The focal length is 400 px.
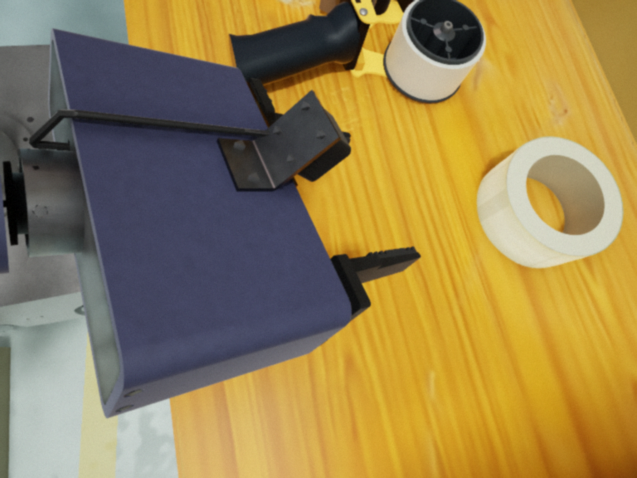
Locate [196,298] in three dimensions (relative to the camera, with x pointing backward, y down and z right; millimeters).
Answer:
(-123, 18, -38)

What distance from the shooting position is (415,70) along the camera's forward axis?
0.38m

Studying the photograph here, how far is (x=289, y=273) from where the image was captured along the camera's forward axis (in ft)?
0.48

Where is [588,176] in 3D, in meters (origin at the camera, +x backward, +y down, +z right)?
(-0.366, -0.058, 0.249)

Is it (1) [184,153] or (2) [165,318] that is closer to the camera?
(2) [165,318]

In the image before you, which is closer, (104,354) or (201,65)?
(104,354)

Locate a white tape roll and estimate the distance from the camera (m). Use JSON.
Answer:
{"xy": [600, 217], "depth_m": 0.353}

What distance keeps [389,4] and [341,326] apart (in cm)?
41.5

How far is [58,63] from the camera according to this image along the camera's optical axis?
0.501 ft

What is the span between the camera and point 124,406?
12.2 centimetres

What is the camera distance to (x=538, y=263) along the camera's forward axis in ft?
1.20

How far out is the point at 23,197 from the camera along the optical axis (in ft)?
0.42

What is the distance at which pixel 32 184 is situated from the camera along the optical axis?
4.86 inches

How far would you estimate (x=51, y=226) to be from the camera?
12.8 cm

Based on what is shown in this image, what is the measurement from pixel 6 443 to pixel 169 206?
1113 millimetres

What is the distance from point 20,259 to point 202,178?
758 millimetres

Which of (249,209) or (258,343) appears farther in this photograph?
(249,209)

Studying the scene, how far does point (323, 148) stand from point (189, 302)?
77 mm
